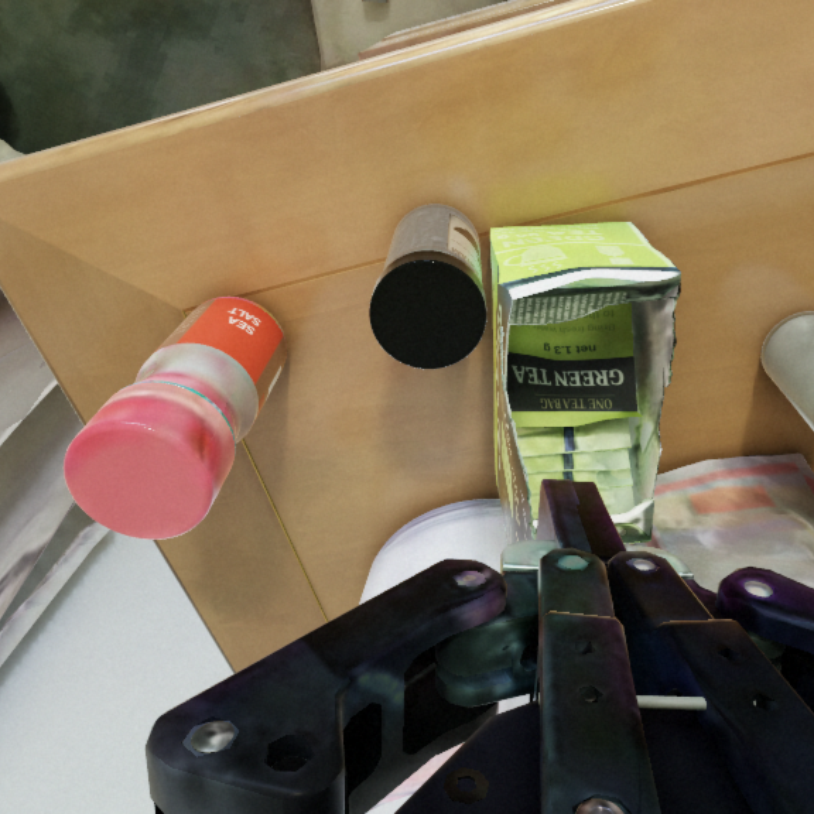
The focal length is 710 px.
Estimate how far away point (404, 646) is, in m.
0.102
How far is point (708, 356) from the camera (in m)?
0.383
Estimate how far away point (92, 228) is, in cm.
34.7
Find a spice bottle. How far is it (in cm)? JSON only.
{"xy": [797, 369], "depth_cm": 34.0}
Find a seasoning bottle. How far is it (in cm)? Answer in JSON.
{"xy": [211, 344], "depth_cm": 31.1}
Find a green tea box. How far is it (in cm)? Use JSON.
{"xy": [587, 346], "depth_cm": 33.8}
